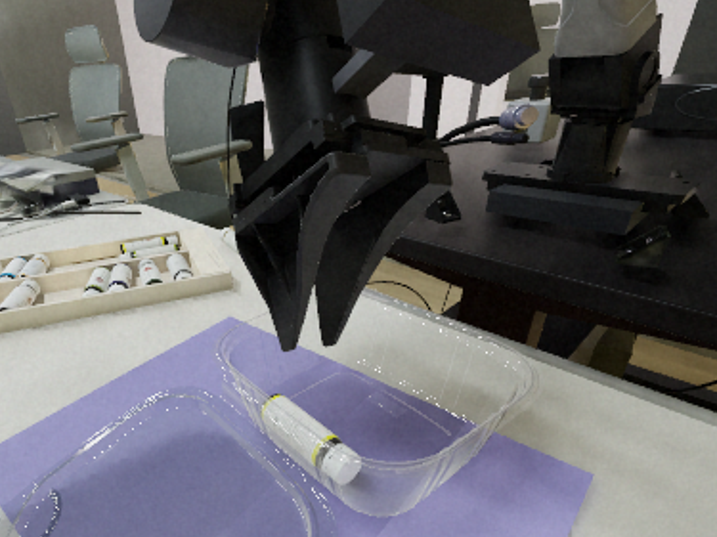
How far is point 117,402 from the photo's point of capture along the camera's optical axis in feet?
1.054

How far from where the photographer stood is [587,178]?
1.924ft

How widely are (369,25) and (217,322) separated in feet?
1.100

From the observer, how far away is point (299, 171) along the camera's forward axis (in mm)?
248

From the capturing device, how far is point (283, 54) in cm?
26.0

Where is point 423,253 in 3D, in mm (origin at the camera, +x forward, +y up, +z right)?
(572, 9, 59)

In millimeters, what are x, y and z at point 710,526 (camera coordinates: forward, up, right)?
(281, -145, 181)

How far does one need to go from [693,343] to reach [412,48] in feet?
1.383

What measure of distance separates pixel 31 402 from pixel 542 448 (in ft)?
1.270

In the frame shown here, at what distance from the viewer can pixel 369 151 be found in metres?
0.225

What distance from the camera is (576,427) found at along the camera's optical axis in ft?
1.140

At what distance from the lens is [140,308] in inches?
18.46

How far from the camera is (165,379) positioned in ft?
1.160
